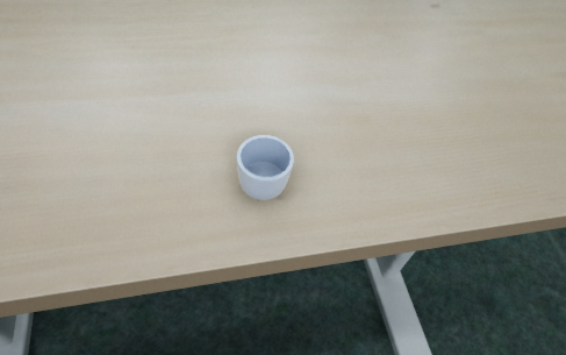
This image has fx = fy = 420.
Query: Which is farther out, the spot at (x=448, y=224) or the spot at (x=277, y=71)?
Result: Farther: the spot at (x=277, y=71)
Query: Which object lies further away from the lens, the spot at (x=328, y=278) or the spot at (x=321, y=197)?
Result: I think the spot at (x=328, y=278).
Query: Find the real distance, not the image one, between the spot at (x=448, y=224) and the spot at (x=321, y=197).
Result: Close to 71 millimeters.
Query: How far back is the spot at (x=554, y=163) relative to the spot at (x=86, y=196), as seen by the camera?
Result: Roughly 46 millimeters.
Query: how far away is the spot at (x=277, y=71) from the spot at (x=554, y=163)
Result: Close to 189 millimeters.
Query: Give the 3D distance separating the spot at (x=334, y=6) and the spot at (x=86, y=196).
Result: Roughly 240 millimeters.
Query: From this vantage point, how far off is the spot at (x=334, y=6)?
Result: I'd estimate 341 millimeters.
